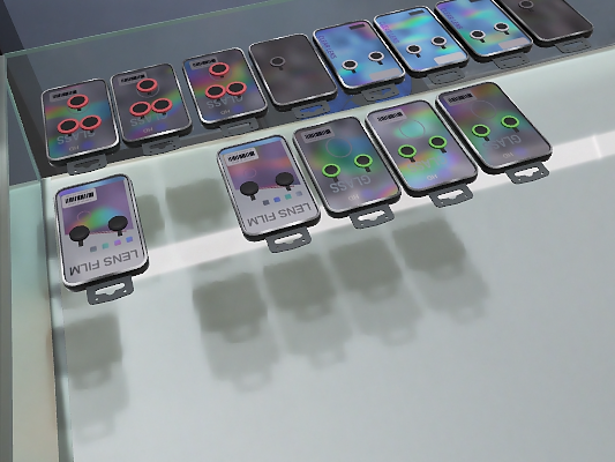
Estimate the distance between the camera and the point at <279, 50>. Report lengths in centimeters. Round it. Digits only.
Answer:
57
Which is at less depth: the point at <556, 25> or the packet at <340, 169>?
Answer:
packet at <340, 169>
What's the distance to the point at <442, 23> from the camera position? Report lengths in centimeters. Round it. Digits only.
Answer:
59
